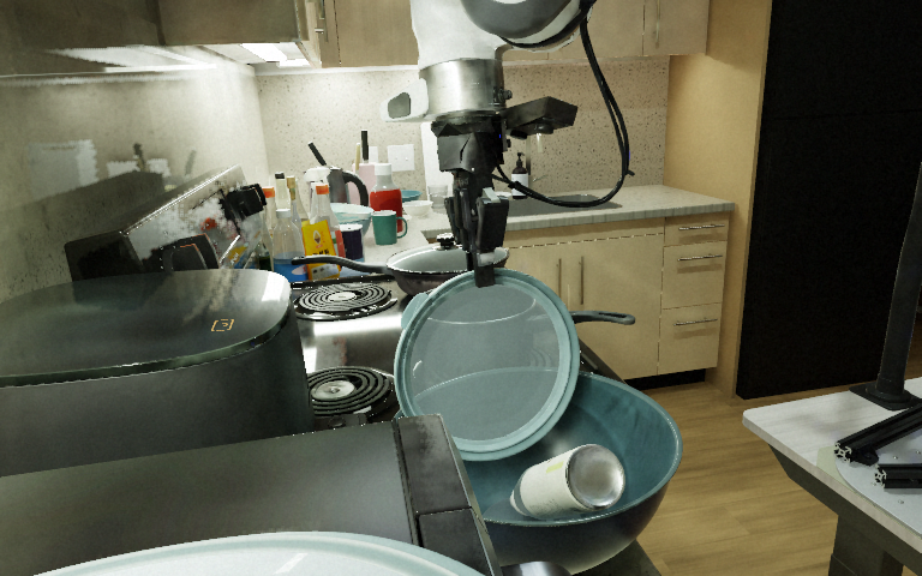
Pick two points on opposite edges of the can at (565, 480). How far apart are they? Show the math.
Real size ≈ 5.1 cm
Edge pixels: (559, 456), (574, 514)
Size in pixels = √((574 - 559)² + (514 - 456)²) = 60 px
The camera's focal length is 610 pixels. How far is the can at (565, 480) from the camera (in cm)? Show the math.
Distance from the camera = focal length · real size / size in pixels = 610 · 5.1 / 60 = 51.9 cm
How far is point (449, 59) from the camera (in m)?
0.582
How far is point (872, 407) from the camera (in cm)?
101.7
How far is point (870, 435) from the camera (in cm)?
88.3
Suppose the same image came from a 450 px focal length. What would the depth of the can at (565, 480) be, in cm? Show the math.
Distance from the camera = focal length · real size / size in pixels = 450 · 5.1 / 60 = 38.2 cm
